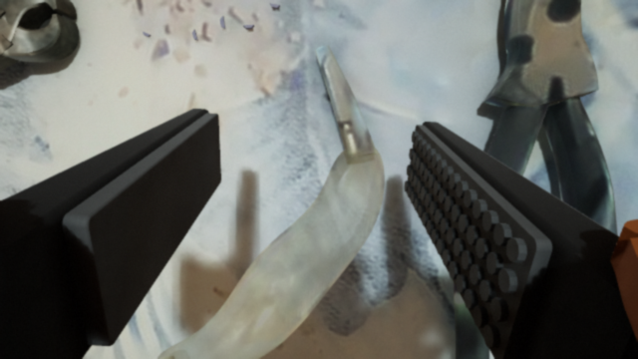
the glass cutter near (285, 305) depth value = 155 mm.
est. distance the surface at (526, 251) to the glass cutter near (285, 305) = 122 mm.
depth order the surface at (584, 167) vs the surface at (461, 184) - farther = The surface at (584, 167).
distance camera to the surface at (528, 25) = 149 mm.
